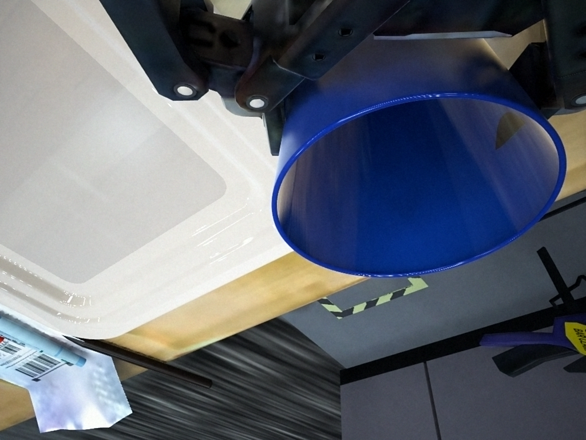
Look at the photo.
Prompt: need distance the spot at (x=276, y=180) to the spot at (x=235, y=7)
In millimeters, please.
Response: about 110 mm

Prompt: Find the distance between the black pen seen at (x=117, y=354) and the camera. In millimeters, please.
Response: about 382 mm

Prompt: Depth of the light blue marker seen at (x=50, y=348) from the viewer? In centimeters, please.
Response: about 37.0 cm

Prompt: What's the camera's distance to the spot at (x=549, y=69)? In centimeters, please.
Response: about 11.6 cm

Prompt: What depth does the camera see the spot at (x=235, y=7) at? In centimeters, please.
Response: about 18.0 cm

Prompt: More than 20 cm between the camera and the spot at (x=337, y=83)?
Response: no

